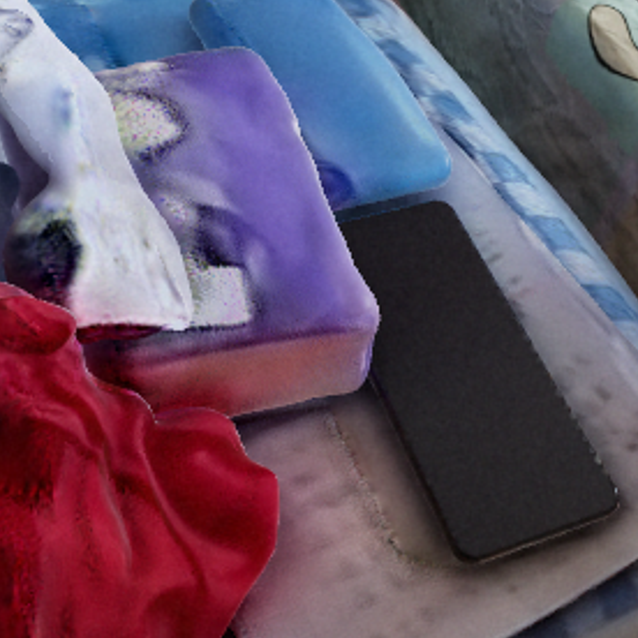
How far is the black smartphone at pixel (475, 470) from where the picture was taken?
Roughly 35.2 centimeters from the viewpoint.
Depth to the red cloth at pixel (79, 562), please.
It's 26.6 centimeters away.
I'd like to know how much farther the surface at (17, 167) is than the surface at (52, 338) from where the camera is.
Close to 7.5 centimeters.
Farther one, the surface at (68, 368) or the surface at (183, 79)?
The surface at (183, 79) is further away.
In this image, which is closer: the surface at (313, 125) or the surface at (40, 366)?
The surface at (40, 366), by the look of it.
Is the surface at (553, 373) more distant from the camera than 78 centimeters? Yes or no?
No
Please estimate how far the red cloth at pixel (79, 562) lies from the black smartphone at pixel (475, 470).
Roughly 14.6 centimeters.
